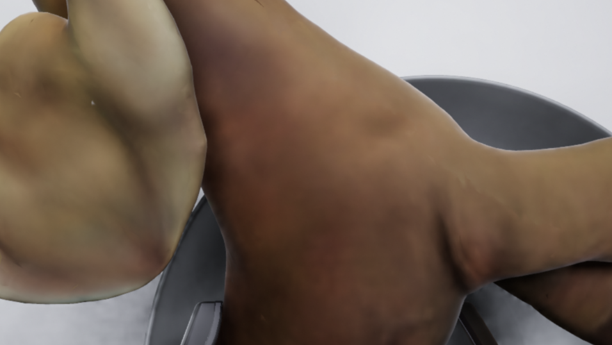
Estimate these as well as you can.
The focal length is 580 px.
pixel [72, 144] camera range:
97 millimeters
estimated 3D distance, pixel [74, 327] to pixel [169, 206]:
131 millimeters
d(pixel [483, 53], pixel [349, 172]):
177 millimeters
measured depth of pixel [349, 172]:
104 millimeters
